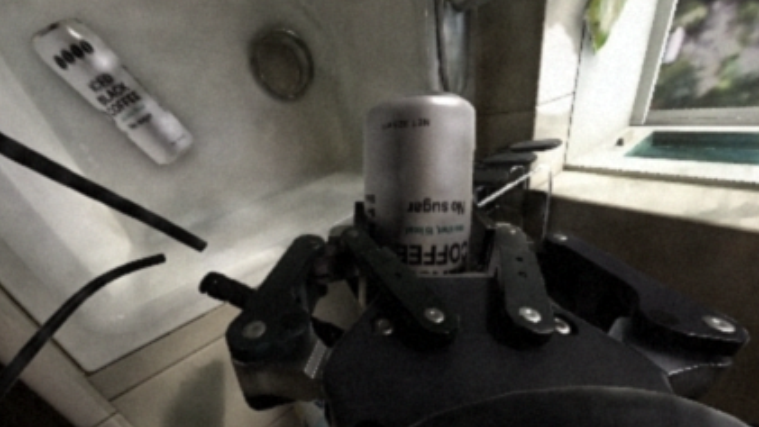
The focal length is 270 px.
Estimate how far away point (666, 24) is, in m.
0.506
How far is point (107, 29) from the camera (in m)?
0.322
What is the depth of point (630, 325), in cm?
8.0
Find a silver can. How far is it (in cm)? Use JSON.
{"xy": [170, 136], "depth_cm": 33.5}
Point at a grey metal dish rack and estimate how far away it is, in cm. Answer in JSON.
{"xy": [527, 202], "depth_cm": 42.0}
